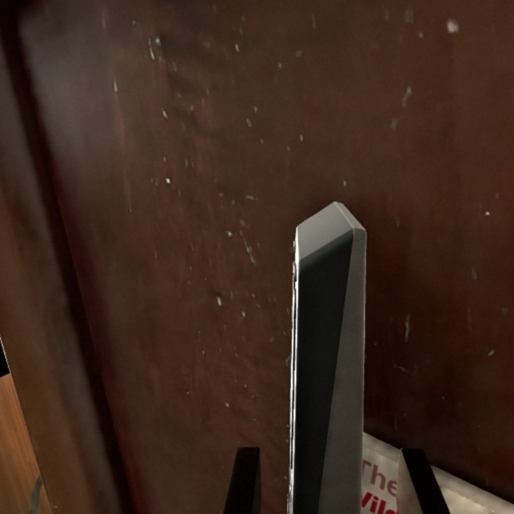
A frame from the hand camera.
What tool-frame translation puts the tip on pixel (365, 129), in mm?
12 millimetres right, 103 millimetres up and 28 millimetres forward from the fingertips.
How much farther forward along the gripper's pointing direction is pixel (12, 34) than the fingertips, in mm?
About 101 millimetres, forward only.
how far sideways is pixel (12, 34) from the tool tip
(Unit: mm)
Roughly 141 millimetres left.
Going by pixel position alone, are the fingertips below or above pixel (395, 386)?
In the photo, the fingertips are below pixel (395, 386).
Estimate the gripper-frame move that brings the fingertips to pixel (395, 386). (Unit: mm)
25 millimetres right, 16 millimetres up and 19 millimetres forward in the hand's frame.
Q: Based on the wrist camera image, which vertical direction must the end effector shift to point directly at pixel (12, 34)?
Shift up, then it points at pixel (12, 34).
